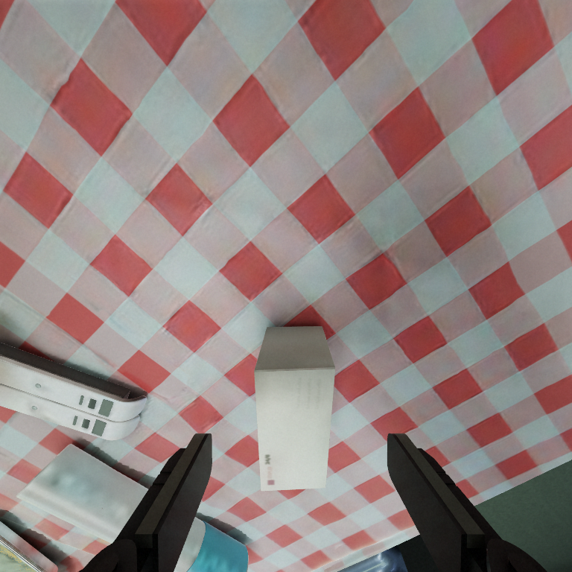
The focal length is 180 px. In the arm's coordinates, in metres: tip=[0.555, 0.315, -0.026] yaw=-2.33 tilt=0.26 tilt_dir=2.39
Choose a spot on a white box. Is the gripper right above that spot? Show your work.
White box: pixel (280, 382)
Spot straight below the gripper: (295, 389)
Gap right in the image: about -0.010 m
Gap up in the image: about 0.007 m
Image right, in the arm's axes = (cos(yaw), sin(yaw)) = (cos(-2.33), sin(-2.33)) = (-0.688, -0.725)
Image up, in the arm's axes = (-sin(yaw), cos(yaw)) = (0.725, -0.688)
Move = gap right * image right + gap up * image up = -0.010 * (-0.688, -0.725) + 0.007 * (0.725, -0.688) = (0.012, 0.002) m
Target = tip + move = (0.555, 0.315) + (0.012, 0.002) = (0.567, 0.317) m
Length of the move = sqrt(0.012^2 + 0.002^2) = 0.012 m
Lined up (within 0.02 m)? 0.012 < 0.02, so yes
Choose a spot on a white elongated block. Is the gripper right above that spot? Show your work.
White elongated block: pixel (51, 385)
Spot straight below the gripper: (295, 389)
Gap right in the image: about -0.232 m
Gap up in the image: about -0.036 m (as if seen from straight overhead; perspective puts the point's pixel above the landing spot)
Image right, in the arm's axes = (cos(yaw), sin(yaw)) = (cos(-2.33), sin(-2.33)) = (-0.688, -0.725)
Image up, in the arm's axes = (-sin(yaw), cos(yaw)) = (0.725, -0.688)
Move = gap right * image right + gap up * image up = -0.232 * (-0.688, -0.725) + (-0.036) * (0.725, -0.688) = (0.134, 0.193) m
Target = tip + move = (0.555, 0.315) + (0.134, 0.193) = (0.689, 0.508) m
Length of the move = sqrt(0.134^2 + 0.193^2) = 0.235 m
Lined up (within 0.02 m)? 0.235 >= 0.02, so no
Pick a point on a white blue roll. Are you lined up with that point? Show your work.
White blue roll: pixel (105, 492)
Spot straight below the gripper: (295, 389)
Gap right in the image: about -0.210 m
Gap up in the image: about -0.176 m
Image right, in the arm's axes = (cos(yaw), sin(yaw)) = (cos(-2.33), sin(-2.33)) = (-0.688, -0.725)
Image up, in the arm's axes = (-sin(yaw), cos(yaw)) = (0.725, -0.688)
Move = gap right * image right + gap up * image up = -0.210 * (-0.688, -0.725) + (-0.176) * (0.725, -0.688) = (0.017, 0.273) m
Target = tip + move = (0.555, 0.315) + (0.017, 0.273) = (0.572, 0.588) m
Length of the move = sqrt(0.017^2 + 0.273^2) = 0.274 m
Lined up (within 0.02 m)? 0.274 >= 0.02, so no
